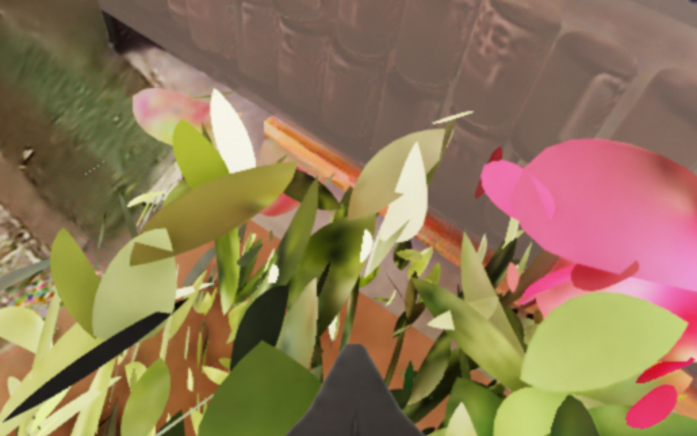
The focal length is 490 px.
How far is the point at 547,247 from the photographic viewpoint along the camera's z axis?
12.3cm

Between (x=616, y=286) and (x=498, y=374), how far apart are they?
0.062m

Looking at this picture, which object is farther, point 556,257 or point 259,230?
point 259,230

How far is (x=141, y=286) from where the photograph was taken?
0.509 ft

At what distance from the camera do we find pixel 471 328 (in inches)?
5.96

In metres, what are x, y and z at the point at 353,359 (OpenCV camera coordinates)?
(0.001, 0.029, 0.100)

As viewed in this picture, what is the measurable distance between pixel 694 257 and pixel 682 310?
4.2 centimetres

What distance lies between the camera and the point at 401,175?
15.4 centimetres

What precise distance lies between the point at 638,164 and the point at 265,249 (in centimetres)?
20.7

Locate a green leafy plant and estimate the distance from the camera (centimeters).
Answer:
[583, 420], 13.1 centimeters

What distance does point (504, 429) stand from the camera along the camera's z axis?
140 millimetres

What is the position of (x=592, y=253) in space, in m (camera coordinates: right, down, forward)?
(0.062, 0.009, 0.124)

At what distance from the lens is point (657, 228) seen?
13.4 cm

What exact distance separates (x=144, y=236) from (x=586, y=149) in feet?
0.449

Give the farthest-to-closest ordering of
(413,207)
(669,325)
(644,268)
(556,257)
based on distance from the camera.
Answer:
(556,257), (413,207), (644,268), (669,325)

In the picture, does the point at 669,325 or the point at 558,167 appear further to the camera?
the point at 558,167

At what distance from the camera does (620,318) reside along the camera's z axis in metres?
0.104

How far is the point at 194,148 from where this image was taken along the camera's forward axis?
184mm
